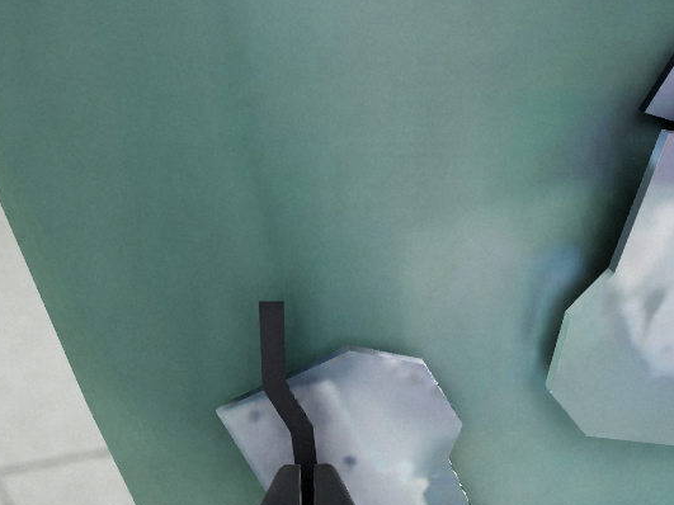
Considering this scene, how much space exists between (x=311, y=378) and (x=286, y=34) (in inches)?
2.06

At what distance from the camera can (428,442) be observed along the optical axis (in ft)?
0.365

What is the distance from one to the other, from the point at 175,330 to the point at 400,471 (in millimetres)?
46

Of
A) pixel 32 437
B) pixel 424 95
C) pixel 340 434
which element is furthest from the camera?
pixel 32 437

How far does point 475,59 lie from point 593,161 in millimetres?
23

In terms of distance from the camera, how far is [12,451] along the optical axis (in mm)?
1033

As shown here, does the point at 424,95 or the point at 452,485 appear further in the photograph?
the point at 452,485

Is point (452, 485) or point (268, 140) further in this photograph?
point (452, 485)

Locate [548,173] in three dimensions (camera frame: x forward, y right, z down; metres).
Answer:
(0.094, 0.030, -0.011)

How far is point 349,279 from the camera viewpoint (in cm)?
10.0

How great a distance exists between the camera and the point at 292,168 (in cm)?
9.1

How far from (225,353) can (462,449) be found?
0.045m

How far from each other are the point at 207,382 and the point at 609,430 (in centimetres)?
6.3

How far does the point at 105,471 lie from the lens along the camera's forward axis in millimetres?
1060

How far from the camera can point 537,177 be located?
9.4cm

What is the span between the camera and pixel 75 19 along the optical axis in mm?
81

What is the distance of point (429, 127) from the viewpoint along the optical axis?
90 mm

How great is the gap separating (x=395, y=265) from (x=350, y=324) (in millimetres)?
12

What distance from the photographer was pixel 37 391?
987mm

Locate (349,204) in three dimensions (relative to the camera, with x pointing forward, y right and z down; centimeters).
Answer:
(9.4, 0.2, -0.7)

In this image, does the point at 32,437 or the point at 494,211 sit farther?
the point at 32,437

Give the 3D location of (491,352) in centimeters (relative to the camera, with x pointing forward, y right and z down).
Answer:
(10.7, 2.5, 1.6)

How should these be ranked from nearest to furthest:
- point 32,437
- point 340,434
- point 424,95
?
1. point 424,95
2. point 340,434
3. point 32,437
